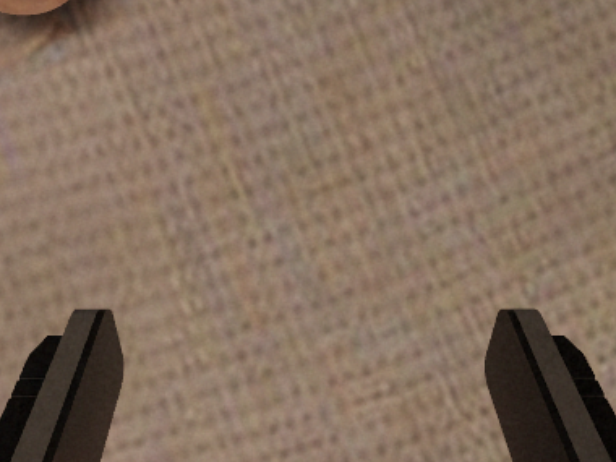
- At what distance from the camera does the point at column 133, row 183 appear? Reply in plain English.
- The camera is separated from the point at column 133, row 183 by 26 centimeters.
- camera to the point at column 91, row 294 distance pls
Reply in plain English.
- Measured from the camera, the point at column 91, row 294 is 26 centimeters away.
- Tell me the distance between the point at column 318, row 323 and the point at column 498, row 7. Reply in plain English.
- Taking depth into account, the point at column 318, row 323 and the point at column 498, row 7 are 16 centimeters apart.
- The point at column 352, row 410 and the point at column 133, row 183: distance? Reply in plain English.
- The distance of the point at column 352, row 410 from the point at column 133, row 183 is about 14 centimeters.
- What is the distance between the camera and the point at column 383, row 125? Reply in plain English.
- The camera sees the point at column 383, row 125 at a depth of 27 centimeters.
